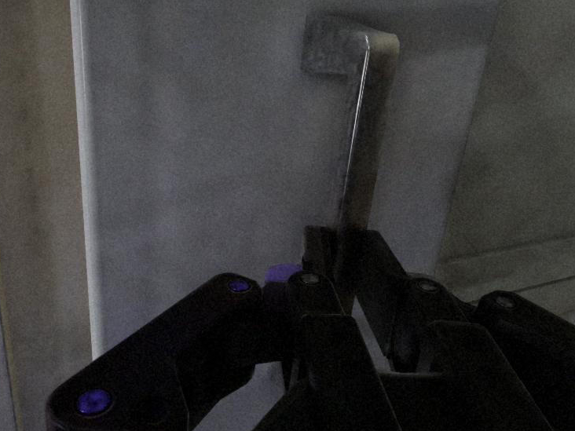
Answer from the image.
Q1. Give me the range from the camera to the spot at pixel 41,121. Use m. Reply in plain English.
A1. Close to 0.31 m.

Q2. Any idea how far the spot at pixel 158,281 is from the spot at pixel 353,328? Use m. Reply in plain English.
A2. Estimated: 0.09 m.

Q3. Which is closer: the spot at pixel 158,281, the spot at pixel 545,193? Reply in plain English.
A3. I'd say the spot at pixel 158,281.

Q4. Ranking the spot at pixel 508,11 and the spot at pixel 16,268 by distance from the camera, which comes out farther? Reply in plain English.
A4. The spot at pixel 508,11 is the more distant one.

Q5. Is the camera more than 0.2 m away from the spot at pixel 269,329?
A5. No.

